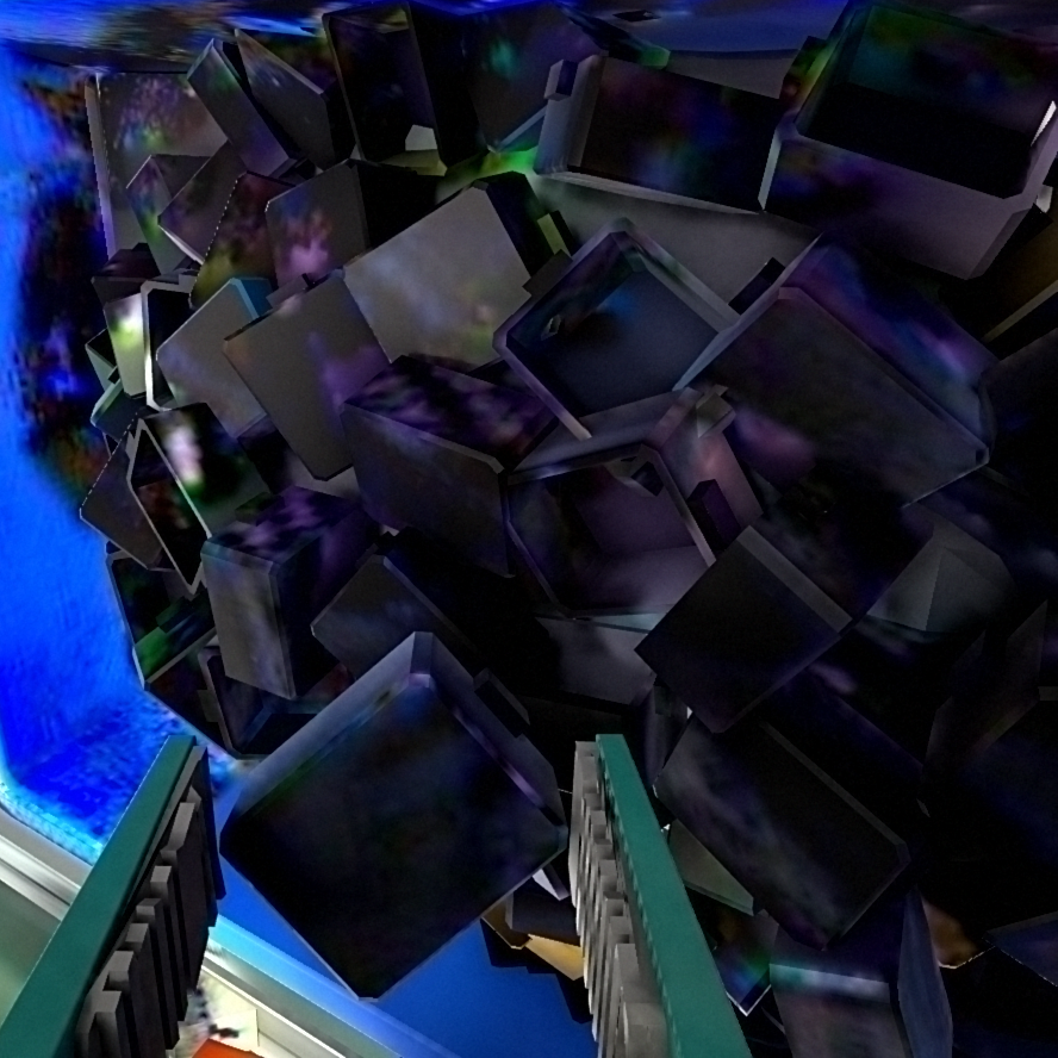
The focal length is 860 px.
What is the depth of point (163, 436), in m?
0.219
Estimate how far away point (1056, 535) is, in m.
0.136
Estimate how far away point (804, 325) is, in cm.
13.1
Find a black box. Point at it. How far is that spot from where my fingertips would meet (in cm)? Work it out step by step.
Where the fingertips would meet: at (397, 805), depth ≈ 13.2 cm
Black box: at (415, 819), depth ≈ 12.2 cm
Ahead = object depth - fingertip depth = 12.2 - 13.2 = -1.0 cm
Right of the fingertips ≈ 0.3 cm
Down from the fingertips ≈ -0.2 cm
Straight-line distance = √(ahead² + right² + down²) = √((-1.0)² + 0.3² + (-0.2)²) = 1.1 cm
